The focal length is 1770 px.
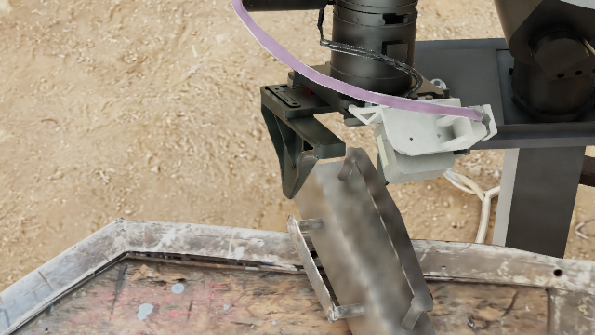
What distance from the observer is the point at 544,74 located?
4.206 feet

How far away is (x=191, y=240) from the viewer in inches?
51.20

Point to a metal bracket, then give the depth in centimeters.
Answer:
(336, 191), 128.1 centimeters

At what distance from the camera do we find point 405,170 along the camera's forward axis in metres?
1.127

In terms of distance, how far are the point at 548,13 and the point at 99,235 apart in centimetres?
36.7

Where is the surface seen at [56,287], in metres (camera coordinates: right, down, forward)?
(-0.175, 0.087, 1.281)

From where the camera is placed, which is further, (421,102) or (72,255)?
(72,255)

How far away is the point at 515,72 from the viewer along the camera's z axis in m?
1.316

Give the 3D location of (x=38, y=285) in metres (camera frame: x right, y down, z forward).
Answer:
(-0.188, 0.085, 1.283)

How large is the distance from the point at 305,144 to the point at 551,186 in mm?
298

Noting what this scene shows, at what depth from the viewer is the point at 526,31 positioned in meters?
1.222

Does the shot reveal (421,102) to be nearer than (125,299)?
Yes

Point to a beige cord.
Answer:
(481, 234)

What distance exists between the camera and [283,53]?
42.74 inches

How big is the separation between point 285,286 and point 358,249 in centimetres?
6.6

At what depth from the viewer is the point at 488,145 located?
1329 millimetres

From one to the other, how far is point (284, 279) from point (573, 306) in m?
0.209

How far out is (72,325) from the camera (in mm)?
1264
